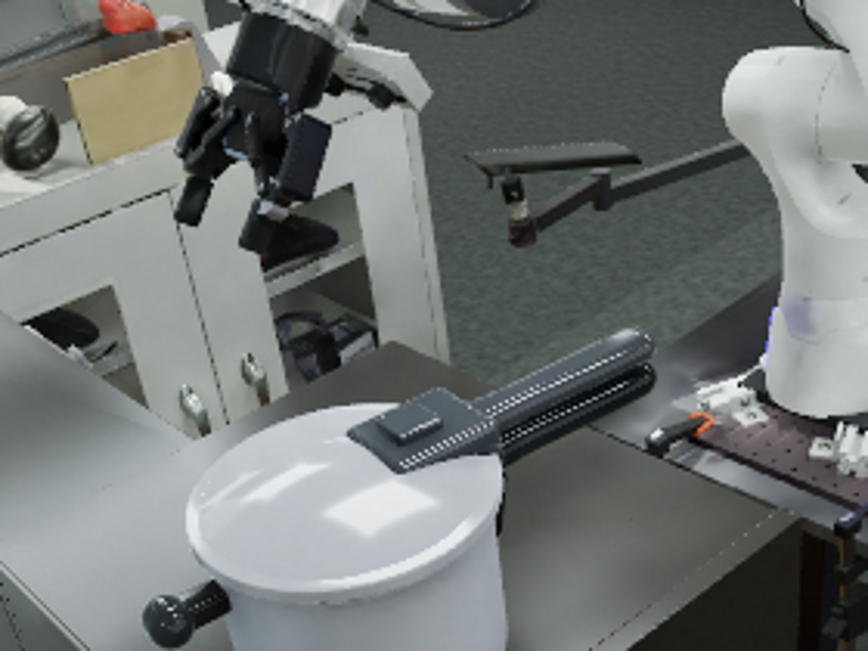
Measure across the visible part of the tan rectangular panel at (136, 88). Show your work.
Actual size ≈ 11.7 cm
Edge pixels: (126, 59), (156, 142)
Size in pixels = sqrt((156 - 126)^2 + (142 - 59)^2) = 88 px
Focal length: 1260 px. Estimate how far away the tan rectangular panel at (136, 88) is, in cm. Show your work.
Distance from the camera = focal length * actual size / size in pixels = 1260 * 11.7 / 88 = 167.5 cm
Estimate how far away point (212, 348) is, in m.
1.903
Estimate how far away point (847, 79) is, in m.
1.224
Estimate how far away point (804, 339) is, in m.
1.390
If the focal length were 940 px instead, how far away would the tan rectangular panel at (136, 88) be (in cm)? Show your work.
Distance from the camera = focal length * actual size / size in pixels = 940 * 11.7 / 88 = 125.0 cm
